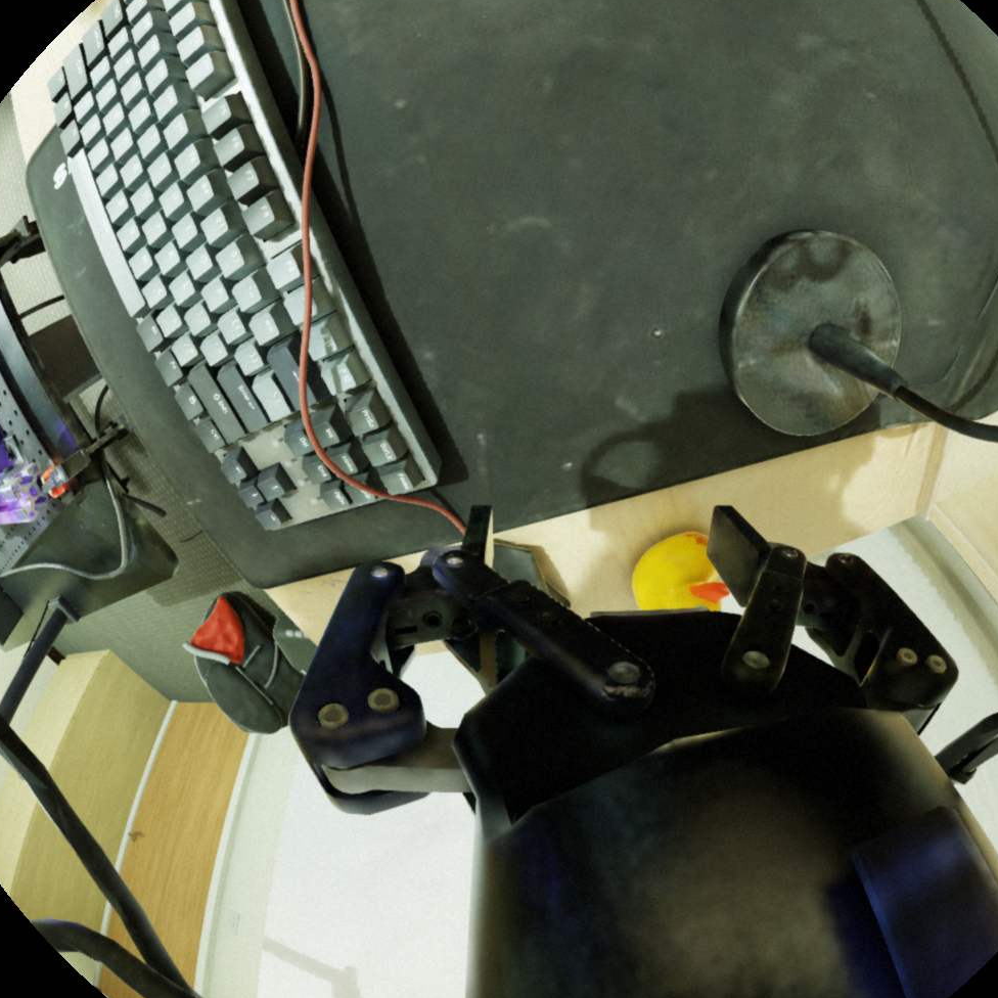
The keyboard cable @ <301, 119> and the black gooseneck microphone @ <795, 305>, which one is more close to the robot fingers? Answer: My pick is the black gooseneck microphone.
Figure out whether the red mouse cable @ <308, 163> lies left or right of the hand. Answer: For the red mouse cable @ <308, 163>, it's left.
Left of the end effector or right of it, where's the keyboard @ <208, 315>? Answer: Left!
From the wrist camera view, is point <693, 141> on the gripper's left side? Answer: No.
